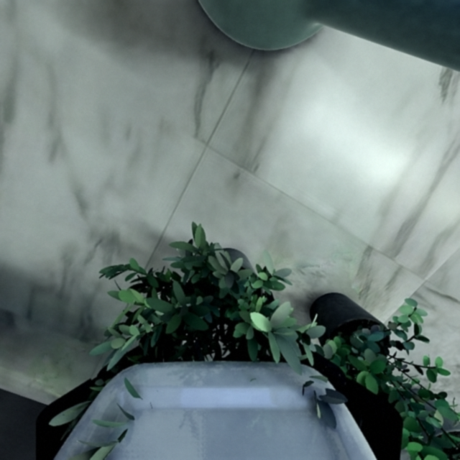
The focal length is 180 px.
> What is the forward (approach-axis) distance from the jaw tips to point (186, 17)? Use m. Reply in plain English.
Counting only the direction the gripper points, point (186, 17) is ahead of the jaw tips by 0.063 metres.
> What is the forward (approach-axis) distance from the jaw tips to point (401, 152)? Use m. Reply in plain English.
Counting only the direction the gripper points, point (401, 152) is ahead of the jaw tips by 0.062 metres.
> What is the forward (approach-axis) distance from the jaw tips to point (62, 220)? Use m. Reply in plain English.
Counting only the direction the gripper points, point (62, 220) is ahead of the jaw tips by 0.063 metres.
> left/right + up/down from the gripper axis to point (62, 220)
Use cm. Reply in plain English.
To line the gripper up with point (62, 220) in its own frame, it should move 18.4 centimetres to the left and 5.9 centimetres up.
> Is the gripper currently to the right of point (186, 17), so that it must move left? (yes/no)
Yes.
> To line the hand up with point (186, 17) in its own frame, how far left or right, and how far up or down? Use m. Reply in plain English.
The alignment correction needed for point (186, 17) in the end effector's frame is 0.032 metres to the left and 0.235 metres up.
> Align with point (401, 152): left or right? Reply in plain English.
Horizontally, point (401, 152) is offset from the gripper to the right.
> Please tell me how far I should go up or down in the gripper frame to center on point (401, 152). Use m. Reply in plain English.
The gripper's vertical error to point (401, 152), expressed in its own frame, is 0.129 metres up.
